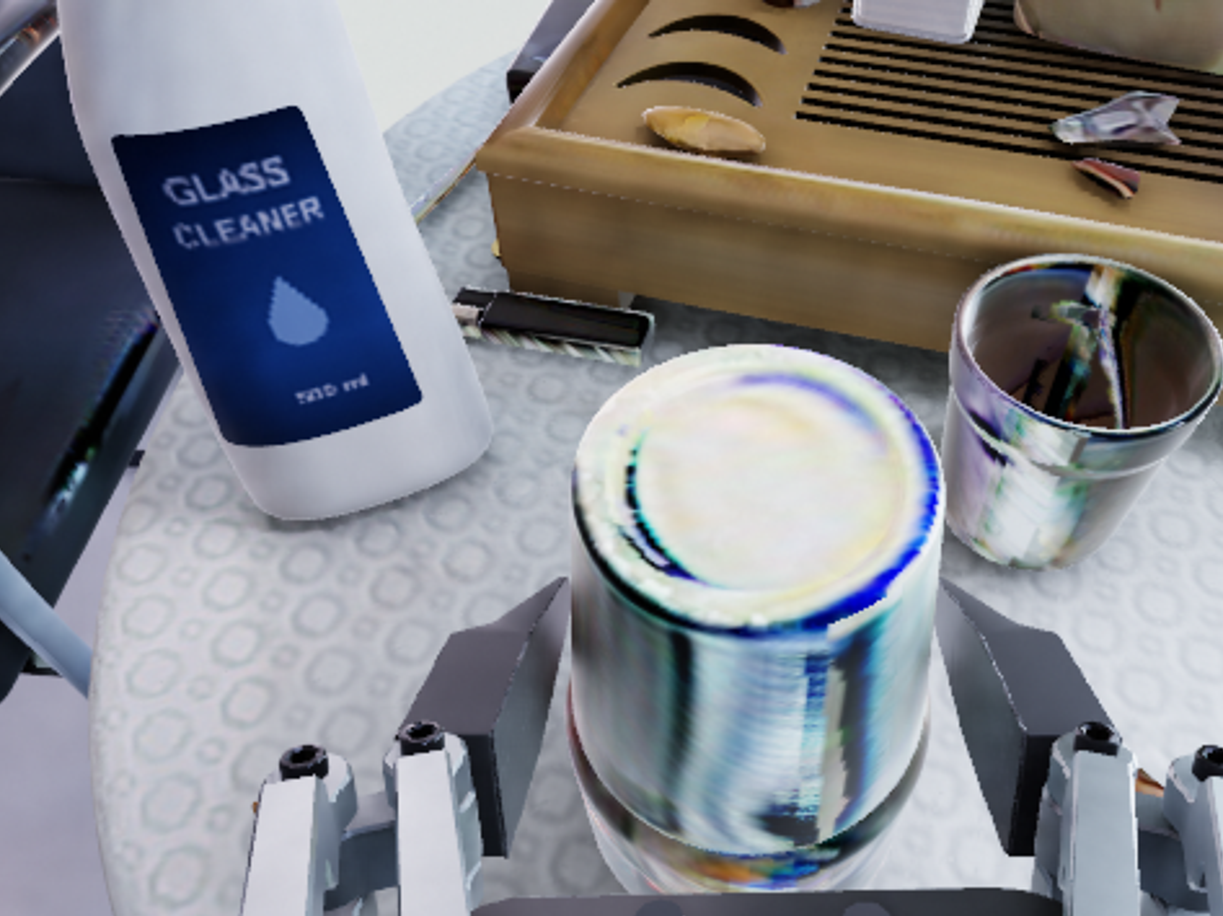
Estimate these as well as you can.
Input: Looking at the picture, what's the actual width of the cup near (1061, 472)?
A: 0.069 metres B: 0.014 metres C: 0.149 metres D: 0.031 metres
Output: A: 0.069 metres
Input: how far is the white spray bottle near (391, 404) from the cup near (1061, 472) in real life
A: 0.042 metres B: 0.089 metres C: 0.406 metres D: 0.190 metres
Output: D: 0.190 metres
Input: Tell me the distance from the viewpoint to the black lighter near (588, 322).
A: 0.358 metres B: 0.523 metres
Output: A: 0.358 metres
